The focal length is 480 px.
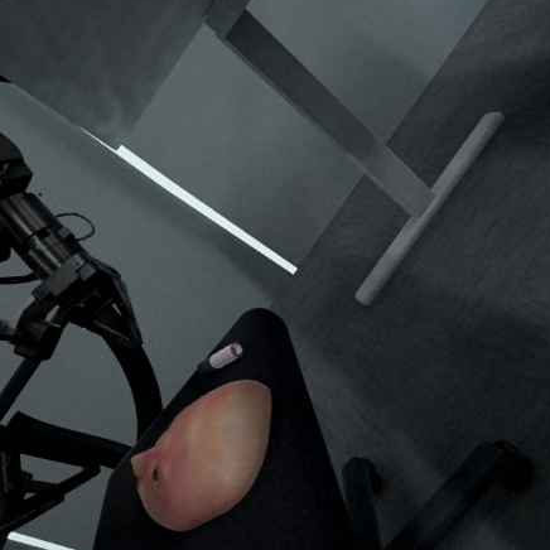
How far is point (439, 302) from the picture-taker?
1.128 metres

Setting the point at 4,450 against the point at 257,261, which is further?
the point at 257,261

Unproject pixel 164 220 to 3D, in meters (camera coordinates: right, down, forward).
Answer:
(-0.399, -0.195, 1.824)

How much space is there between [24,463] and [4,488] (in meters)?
1.834

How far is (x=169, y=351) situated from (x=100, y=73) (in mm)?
1640

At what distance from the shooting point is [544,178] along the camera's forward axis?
3.542 feet

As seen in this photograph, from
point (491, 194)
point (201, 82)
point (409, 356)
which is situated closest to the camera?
point (409, 356)

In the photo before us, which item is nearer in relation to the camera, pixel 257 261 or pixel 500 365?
pixel 500 365

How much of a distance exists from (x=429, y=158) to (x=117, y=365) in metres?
1.368

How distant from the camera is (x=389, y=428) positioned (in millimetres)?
1018

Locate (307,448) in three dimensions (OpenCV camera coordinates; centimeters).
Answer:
(3.0, 15.9, 42.8)

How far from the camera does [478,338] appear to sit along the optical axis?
95.7 cm

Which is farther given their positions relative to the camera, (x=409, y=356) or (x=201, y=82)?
(x=201, y=82)

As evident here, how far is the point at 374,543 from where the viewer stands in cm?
71.5

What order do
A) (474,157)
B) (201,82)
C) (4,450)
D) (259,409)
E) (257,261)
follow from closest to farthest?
(4,450) → (259,409) → (474,157) → (201,82) → (257,261)

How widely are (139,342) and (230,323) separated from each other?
143.5cm

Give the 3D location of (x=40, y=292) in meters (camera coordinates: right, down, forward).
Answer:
(-0.232, 0.019, 0.501)

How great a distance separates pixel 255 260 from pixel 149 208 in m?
0.431

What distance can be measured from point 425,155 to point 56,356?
1502mm

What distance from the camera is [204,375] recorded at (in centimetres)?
66.2

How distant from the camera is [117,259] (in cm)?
181.0

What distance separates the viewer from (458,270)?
3.735ft

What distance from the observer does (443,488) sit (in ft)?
2.246
